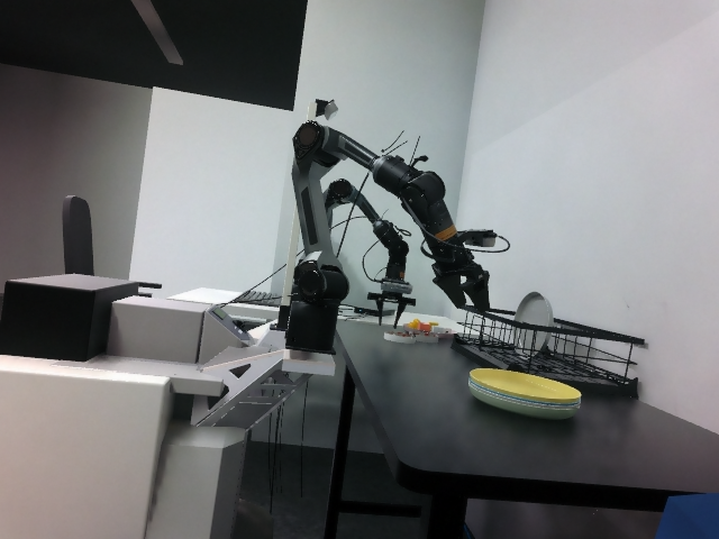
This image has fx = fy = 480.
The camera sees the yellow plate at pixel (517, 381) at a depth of 91.5 centimetres.
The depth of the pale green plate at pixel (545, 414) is 74.6 centimetres.
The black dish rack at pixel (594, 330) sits 120.9 centimetres from the camera.
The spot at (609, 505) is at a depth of 52.8 centimetres.
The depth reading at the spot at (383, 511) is 162.8 centimetres.
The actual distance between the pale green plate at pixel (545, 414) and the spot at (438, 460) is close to 29.3 centimetres.
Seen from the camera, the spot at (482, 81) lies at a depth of 231.6 centimetres.
